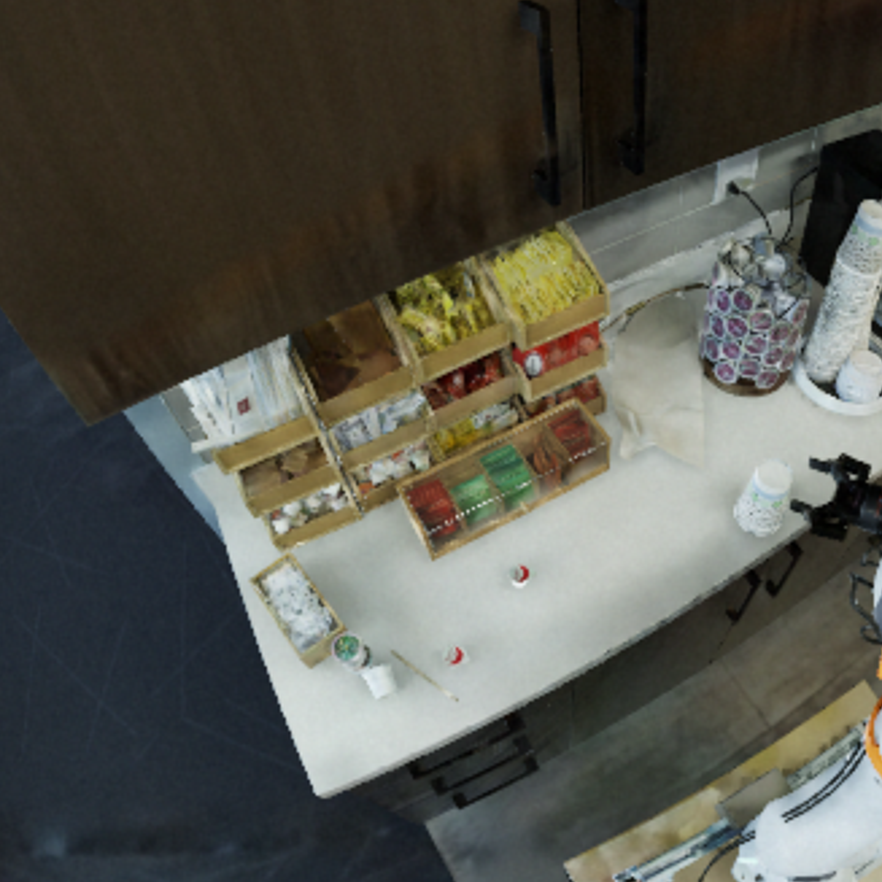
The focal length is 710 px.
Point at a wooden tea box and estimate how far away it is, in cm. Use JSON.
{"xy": [446, 503], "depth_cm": 114.8}
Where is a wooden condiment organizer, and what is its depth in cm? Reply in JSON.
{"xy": [346, 376], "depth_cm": 109.5}
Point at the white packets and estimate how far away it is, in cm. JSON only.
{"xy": [300, 608], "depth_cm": 108.7}
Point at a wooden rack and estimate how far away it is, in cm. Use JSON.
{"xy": [535, 354], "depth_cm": 118.8}
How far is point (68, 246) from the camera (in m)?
0.53
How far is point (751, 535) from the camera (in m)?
1.14
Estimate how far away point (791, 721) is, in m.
1.64
